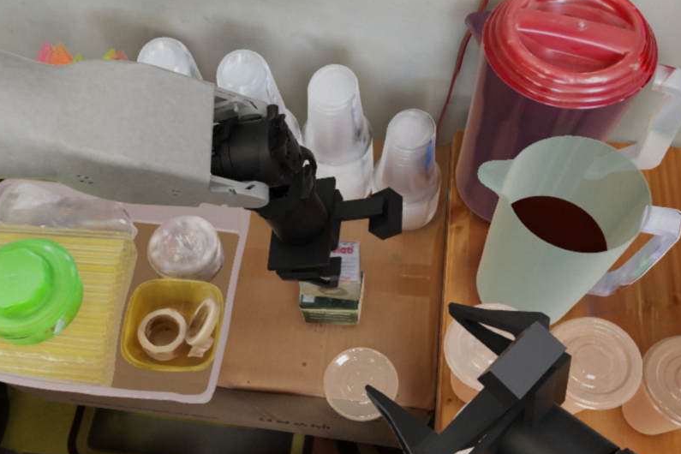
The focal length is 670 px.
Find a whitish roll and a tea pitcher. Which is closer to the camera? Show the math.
Whitish roll: pixel (199, 342), depth ≈ 82.3 cm
Tea pitcher: pixel (579, 203), depth ≈ 73.5 cm
Depths: 73.5 < 82.3
Answer: tea pitcher
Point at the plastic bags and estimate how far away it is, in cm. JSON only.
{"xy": [40, 205], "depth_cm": 91.2}
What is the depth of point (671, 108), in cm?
67.4
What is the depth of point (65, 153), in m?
0.50
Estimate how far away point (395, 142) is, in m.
0.79
